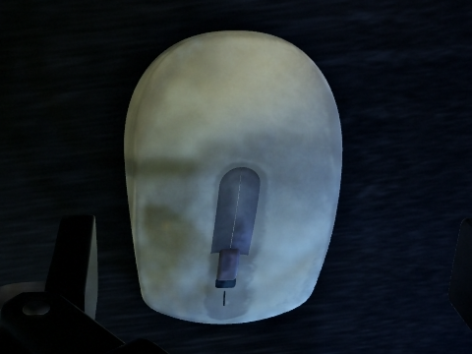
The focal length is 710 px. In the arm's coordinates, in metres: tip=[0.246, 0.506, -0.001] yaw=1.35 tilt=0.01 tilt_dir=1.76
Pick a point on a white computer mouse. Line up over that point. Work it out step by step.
White computer mouse: pixel (256, 104)
Spot straight below the gripper: (254, 202)
Gap right in the image ≈ -0.001 m
Gap up in the image ≈ 0.026 m
Image right, in the arm's axes = (cos(yaw), sin(yaw)) = (cos(1.35), sin(1.35)) = (0.219, 0.976)
Image up, in the arm's axes = (-sin(yaw), cos(yaw)) = (-0.976, 0.219)
Move = gap right × image right + gap up × image up = -0.001 × (0.219, 0.976) + 0.026 × (-0.976, 0.219) = (-0.026, 0.005) m
New position = tip + move = (0.246, 0.506) + (-0.026, 0.005) = (0.220, 0.511) m
Length of the move = √((-0.026)² + 0.005²) = 0.026 m
Lined up to begin with (within 0.02 m)? 0.026 ≥ 0.02, so no
